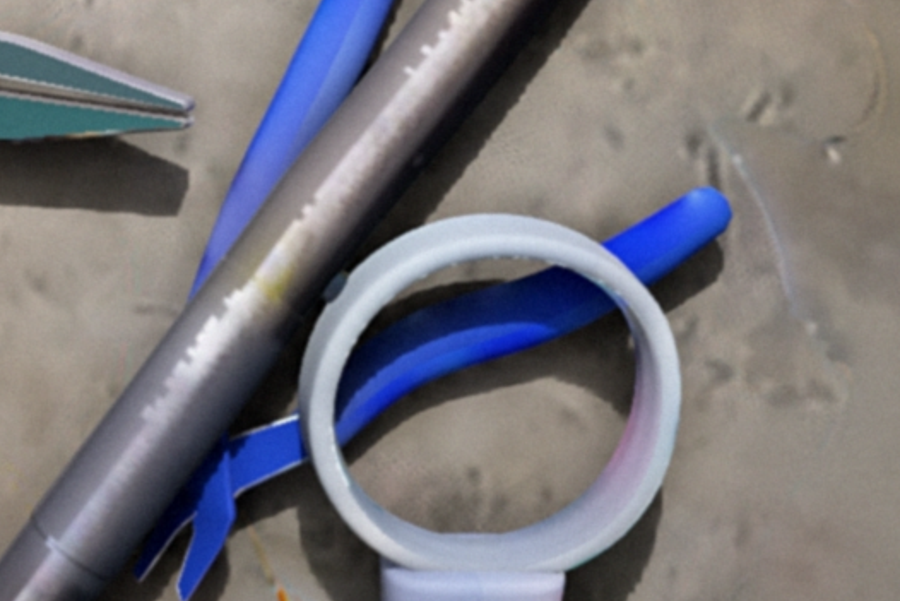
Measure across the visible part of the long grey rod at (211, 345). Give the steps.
True size ≈ 1.7 cm
Opposite edges: (176, 319), (261, 383)
Size in pixels = √((261 − 176)² + (383 − 319)²) = 106 px
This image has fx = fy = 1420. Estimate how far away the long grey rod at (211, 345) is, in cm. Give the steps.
Distance from the camera = focal length × true size ÷ size in pixels = 1420 × 1.7 ÷ 106 = 22.8 cm
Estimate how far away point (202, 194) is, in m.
0.250
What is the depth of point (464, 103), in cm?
23.5
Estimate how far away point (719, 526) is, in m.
0.262
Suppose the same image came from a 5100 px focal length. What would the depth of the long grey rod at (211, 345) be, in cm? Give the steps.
Distance from the camera = focal length × true size ÷ size in pixels = 5100 × 1.7 ÷ 106 = 81.8 cm
